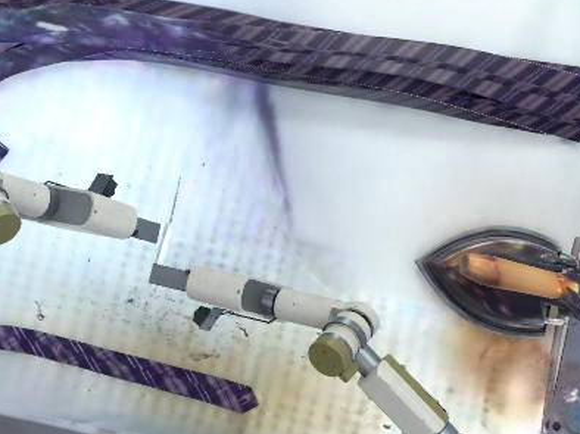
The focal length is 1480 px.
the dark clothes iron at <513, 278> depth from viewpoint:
2.17 m
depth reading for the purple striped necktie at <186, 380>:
2.19 m
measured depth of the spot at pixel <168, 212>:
2.19 m
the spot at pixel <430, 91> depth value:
2.22 m
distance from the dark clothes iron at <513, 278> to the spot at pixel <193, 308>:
0.47 m
